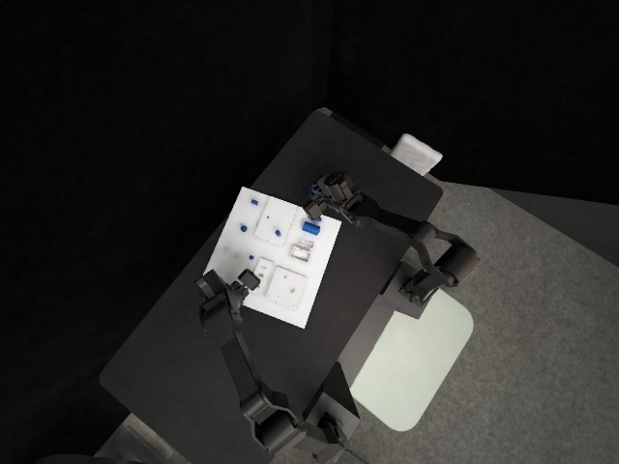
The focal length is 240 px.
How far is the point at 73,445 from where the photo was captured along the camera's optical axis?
1.452m

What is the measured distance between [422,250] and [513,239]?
1730 mm

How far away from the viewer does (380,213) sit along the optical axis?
22.83 inches

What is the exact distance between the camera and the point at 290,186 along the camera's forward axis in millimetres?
886

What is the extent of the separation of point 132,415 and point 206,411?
122.6cm

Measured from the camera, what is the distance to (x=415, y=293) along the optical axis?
690mm

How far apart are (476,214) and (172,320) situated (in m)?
1.953

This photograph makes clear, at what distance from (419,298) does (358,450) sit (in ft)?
4.498

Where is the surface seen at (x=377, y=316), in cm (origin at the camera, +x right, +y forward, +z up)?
(36.3, 127.9, -45.0)

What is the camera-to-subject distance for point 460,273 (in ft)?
1.454

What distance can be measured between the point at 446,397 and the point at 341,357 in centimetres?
84.6

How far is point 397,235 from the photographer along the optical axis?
0.536 metres

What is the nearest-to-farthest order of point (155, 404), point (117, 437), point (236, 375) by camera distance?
point (236, 375), point (155, 404), point (117, 437)

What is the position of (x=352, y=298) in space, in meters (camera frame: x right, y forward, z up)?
(0.145, 0.812, -0.224)

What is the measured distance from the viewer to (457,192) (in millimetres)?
1767

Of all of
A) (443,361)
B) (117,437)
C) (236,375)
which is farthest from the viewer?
(117,437)

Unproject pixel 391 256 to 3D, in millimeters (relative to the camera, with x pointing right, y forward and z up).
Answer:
(285, 838, -86)

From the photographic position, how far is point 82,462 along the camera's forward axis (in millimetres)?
1080

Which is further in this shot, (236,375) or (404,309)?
(404,309)

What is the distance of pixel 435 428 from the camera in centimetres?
148.3

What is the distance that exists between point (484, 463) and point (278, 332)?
5.591 ft

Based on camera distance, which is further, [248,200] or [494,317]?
[494,317]
